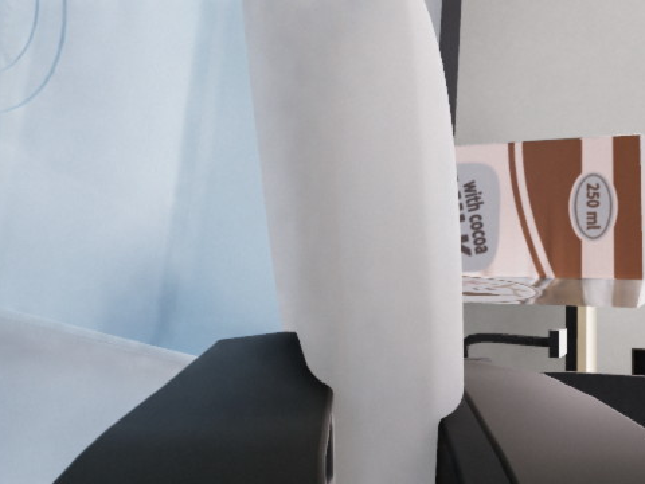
> How far apart, point to point, are the spot at pixel (93, 272) and the spot at pixel (66, 16), in cm?
6.5 cm.
> How distant is the spot at pixel (531, 389) from the spot at pixel (195, 369), in cm?
3.0 cm.
> Now find how far the spot at pixel (74, 296) is from the spot at pixel (261, 370). I need it in cm.
13.5 cm.
